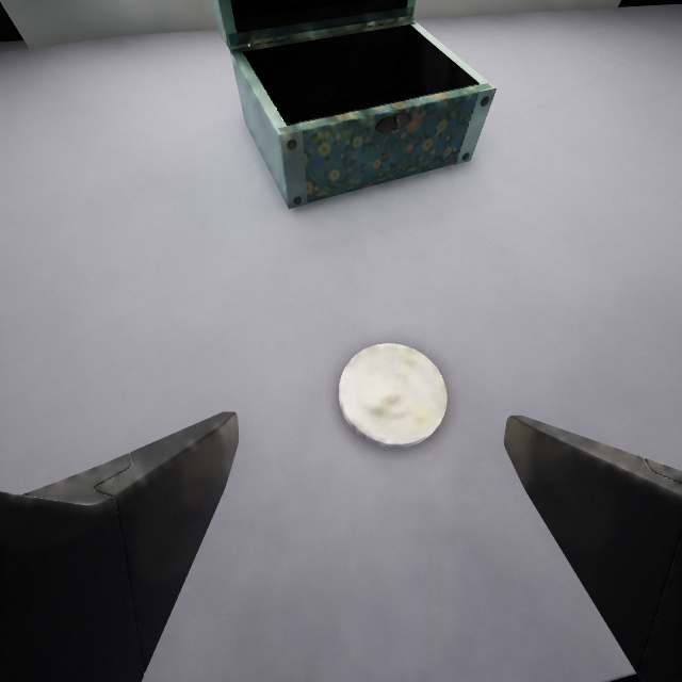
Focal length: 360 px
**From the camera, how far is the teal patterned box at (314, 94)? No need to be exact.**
Approximately 31 centimetres

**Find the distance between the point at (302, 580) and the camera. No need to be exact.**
Approximately 15 centimetres

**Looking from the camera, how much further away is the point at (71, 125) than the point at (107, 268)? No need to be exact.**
Approximately 8 centimetres

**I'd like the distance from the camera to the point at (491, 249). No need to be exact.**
Approximately 25 centimetres

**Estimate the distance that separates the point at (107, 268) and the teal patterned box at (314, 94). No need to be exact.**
Approximately 23 centimetres

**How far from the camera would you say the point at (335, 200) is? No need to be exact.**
Approximately 27 centimetres

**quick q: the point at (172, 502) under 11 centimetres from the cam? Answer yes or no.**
Yes

